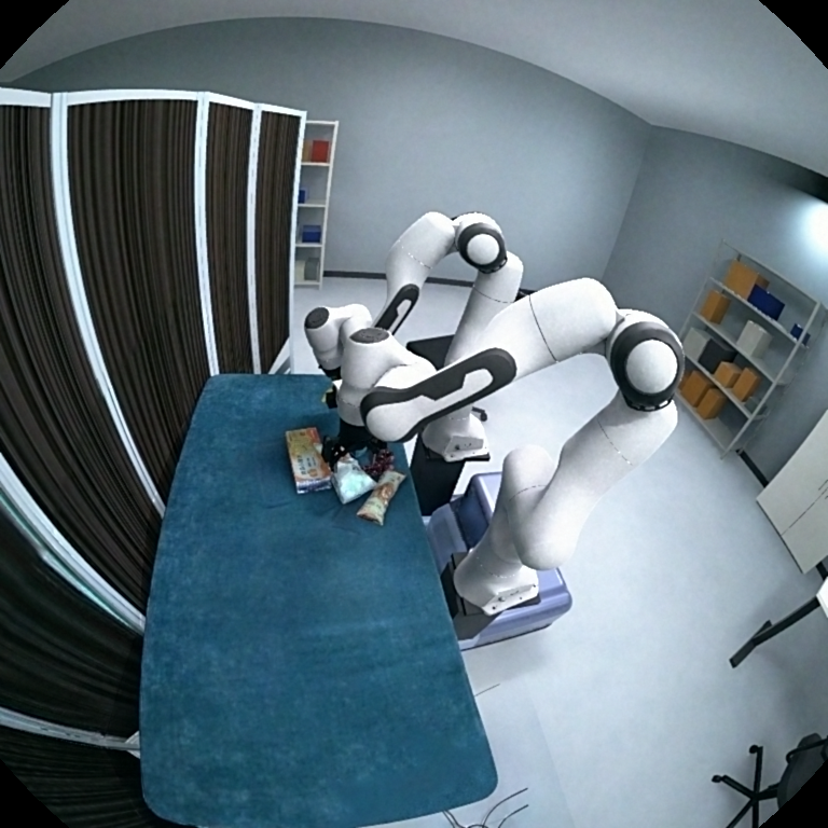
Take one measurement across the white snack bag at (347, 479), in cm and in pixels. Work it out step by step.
Physical size ≈ 9.2 cm
Endpoints: (334, 487), (363, 471)
Apparent size = √((363 − 334)² + (487 − 471)²) = 33 px
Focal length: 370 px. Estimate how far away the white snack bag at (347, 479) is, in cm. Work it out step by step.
Depth = focal length × physical size / apparent size = 370 × 9.2 / 33 = 103.2 cm
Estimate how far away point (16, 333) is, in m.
0.344
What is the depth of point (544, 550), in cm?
52.7
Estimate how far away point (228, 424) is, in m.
1.110
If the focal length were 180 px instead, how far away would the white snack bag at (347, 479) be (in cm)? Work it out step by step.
Depth = focal length × physical size / apparent size = 180 × 9.2 / 33 = 50.2 cm
